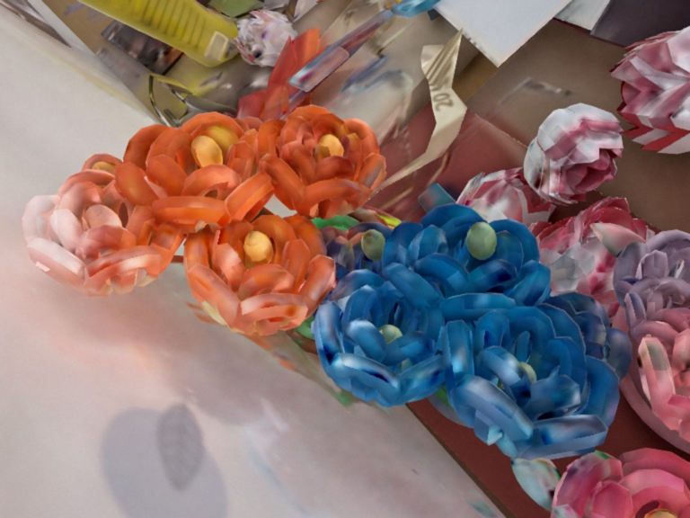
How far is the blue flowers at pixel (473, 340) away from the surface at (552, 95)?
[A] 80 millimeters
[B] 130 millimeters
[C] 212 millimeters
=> [C]
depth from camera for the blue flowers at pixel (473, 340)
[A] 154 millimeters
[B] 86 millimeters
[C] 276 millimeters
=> [A]
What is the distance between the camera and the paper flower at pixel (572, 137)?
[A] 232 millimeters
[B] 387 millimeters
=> [A]
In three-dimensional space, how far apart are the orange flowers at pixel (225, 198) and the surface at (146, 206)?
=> 22 millimeters.
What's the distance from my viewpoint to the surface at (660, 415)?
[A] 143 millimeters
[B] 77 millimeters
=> [A]
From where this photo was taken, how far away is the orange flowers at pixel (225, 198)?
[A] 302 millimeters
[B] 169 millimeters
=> [B]
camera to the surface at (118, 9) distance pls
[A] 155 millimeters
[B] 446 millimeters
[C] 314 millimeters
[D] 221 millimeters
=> [B]
